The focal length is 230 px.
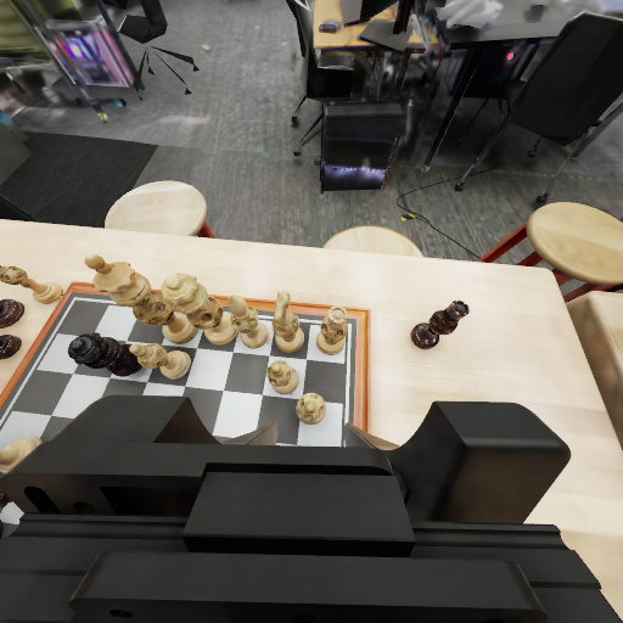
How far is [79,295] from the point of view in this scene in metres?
0.277

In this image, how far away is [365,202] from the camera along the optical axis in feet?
5.788

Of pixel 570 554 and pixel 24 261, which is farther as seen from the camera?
pixel 24 261

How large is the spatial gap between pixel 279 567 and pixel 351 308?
258 mm

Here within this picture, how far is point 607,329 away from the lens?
0.279 m

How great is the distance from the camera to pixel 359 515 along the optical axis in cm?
3.1

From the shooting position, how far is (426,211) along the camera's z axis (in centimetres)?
172.8

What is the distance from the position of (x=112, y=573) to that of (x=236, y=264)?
0.320 metres

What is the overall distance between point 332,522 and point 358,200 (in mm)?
1986

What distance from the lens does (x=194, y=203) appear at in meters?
0.811

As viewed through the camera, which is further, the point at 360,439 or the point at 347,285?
the point at 347,285

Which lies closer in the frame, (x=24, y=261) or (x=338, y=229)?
(x=24, y=261)

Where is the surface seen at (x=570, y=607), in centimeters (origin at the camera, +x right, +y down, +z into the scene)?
(3.1, 3.5, 2.8)

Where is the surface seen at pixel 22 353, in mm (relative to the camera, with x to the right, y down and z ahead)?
(-334, 48, 267)

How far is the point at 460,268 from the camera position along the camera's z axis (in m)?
0.317

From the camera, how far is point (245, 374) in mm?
238

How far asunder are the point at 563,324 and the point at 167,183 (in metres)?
1.130
